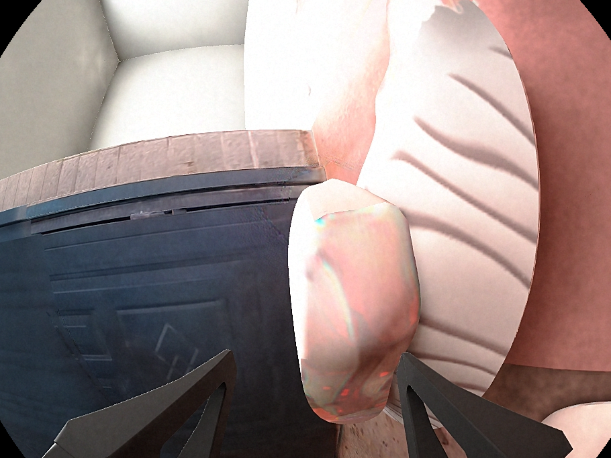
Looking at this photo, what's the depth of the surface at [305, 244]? I'd say 141 millimeters.
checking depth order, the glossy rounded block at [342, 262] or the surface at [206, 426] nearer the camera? I'd say the surface at [206, 426].
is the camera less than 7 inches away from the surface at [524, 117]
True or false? true
